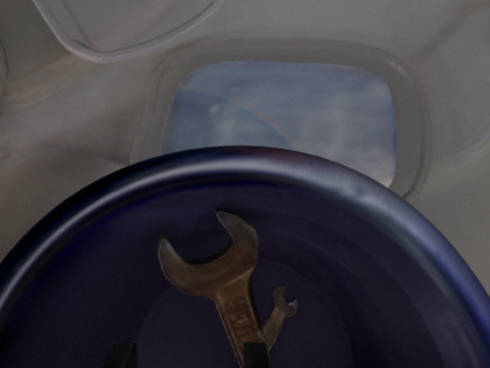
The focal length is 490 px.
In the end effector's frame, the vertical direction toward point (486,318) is down.
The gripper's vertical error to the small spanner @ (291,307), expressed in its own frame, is 6.9 centimetres down.
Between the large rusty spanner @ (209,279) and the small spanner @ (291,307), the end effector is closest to the large rusty spanner.
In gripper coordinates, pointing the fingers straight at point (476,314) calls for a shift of 13.5 centimetres right and 1.9 centimetres down.
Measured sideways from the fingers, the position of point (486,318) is 14.0 centimetres right.
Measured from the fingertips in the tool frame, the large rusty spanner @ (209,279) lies 0.1 centimetres right, 1.6 centimetres down and 13.6 centimetres forward.
